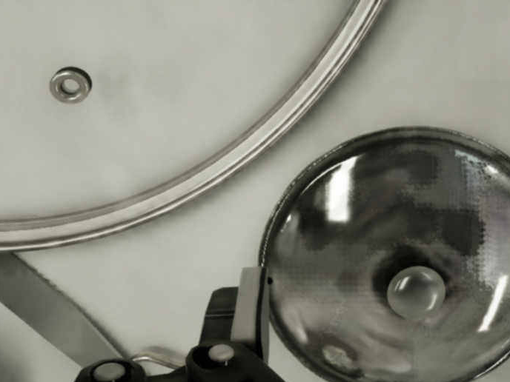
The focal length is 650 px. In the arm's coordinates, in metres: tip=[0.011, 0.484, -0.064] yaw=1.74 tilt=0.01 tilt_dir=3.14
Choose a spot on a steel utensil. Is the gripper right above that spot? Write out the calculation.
Steel utensil: at (27, 297)
Going straight down, the gripper lands at: (396, 257)
Gap right in the picture ~ -0.111 m
Gap up in the picture ~ -0.018 m
Picture right, in the arm's axes = (cos(yaw), sin(yaw)) = (cos(1.74), sin(1.74)) = (-0.168, 0.986)
Picture up, in the arm's axes = (-sin(yaw), cos(yaw)) = (-0.986, -0.168)
Move = gap right * picture right + gap up * picture up = -0.111 * (-0.168, 0.986) + (-0.018) * (-0.986, -0.168) = (0.036, -0.106) m
New position = tip + move = (0.011, 0.484) + (0.036, -0.106) = (0.047, 0.378) m
Distance to move = sqrt(0.036**2 + (-0.106)**2) = 0.112 m
Lined up (within 0.02 m)? 0.112 >= 0.02, so no
